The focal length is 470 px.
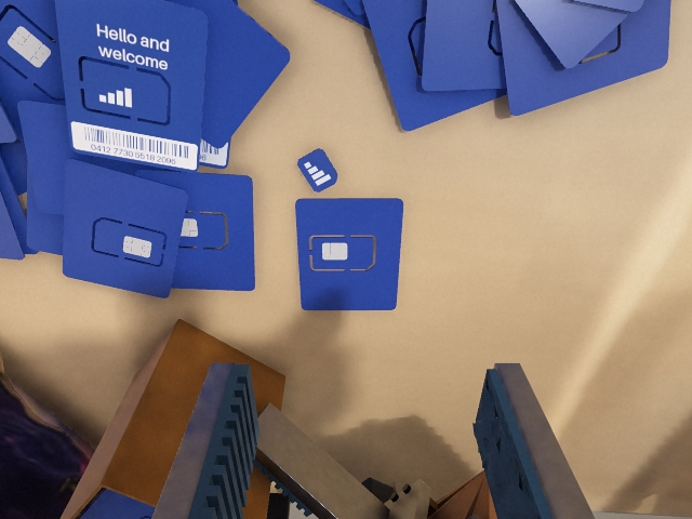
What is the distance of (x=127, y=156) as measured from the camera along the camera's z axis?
16.7 cm

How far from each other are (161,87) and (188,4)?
27 mm

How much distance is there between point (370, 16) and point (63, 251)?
14.9cm

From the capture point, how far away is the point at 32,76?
0.156 metres

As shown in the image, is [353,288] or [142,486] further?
[353,288]

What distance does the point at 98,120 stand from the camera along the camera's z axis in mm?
159

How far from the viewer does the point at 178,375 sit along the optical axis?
0.195m

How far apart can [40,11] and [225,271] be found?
109 millimetres

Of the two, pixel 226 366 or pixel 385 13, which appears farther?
pixel 385 13

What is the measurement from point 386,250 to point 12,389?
192 mm

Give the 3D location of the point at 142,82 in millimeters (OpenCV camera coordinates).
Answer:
(-67, -58, 153)

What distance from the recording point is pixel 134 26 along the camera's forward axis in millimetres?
143

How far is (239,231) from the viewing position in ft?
0.627

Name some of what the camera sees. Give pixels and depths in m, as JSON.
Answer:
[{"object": "blue sim card", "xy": [377, 211], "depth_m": 0.188}]

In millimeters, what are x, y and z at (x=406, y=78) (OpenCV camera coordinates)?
(21, -62, 160)

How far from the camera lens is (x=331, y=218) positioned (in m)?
0.190

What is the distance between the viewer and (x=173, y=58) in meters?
0.149

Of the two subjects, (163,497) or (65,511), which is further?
(65,511)
